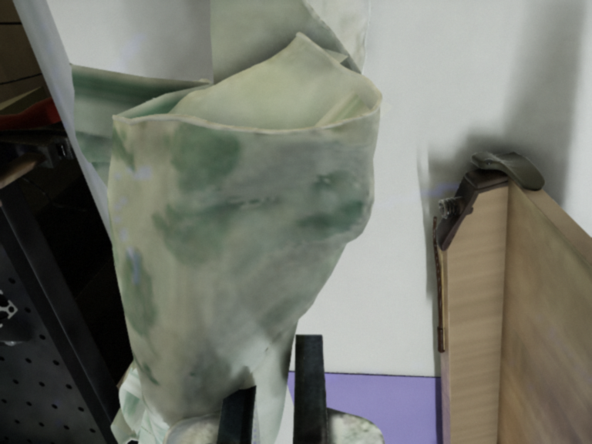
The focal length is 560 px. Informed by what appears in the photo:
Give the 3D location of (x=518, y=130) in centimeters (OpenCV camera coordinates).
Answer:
(12.1, -5.0, 30.6)

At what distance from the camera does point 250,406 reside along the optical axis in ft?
0.40

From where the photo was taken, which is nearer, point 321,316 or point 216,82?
point 216,82

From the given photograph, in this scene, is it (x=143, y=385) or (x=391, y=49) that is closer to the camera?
(x=143, y=385)

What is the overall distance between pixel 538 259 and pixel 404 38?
0.13 m

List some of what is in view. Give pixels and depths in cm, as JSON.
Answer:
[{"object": "patterned cloth", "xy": [282, 193], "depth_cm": 9.2}]

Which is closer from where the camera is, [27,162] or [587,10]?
[587,10]

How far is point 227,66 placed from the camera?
126 millimetres

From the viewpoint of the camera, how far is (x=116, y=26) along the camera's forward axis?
1.095 feet

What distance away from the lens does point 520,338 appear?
1.052 ft

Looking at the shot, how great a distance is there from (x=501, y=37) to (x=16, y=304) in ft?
1.34

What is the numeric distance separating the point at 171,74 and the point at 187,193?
0.27 m

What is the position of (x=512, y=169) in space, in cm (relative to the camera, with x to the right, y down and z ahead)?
(11.1, -2.7, 29.1)

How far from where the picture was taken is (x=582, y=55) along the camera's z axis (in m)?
0.28

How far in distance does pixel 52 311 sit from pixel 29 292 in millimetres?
32

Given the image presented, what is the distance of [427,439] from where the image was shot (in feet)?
1.52

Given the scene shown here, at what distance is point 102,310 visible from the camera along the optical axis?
2.022 feet

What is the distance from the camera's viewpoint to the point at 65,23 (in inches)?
13.44
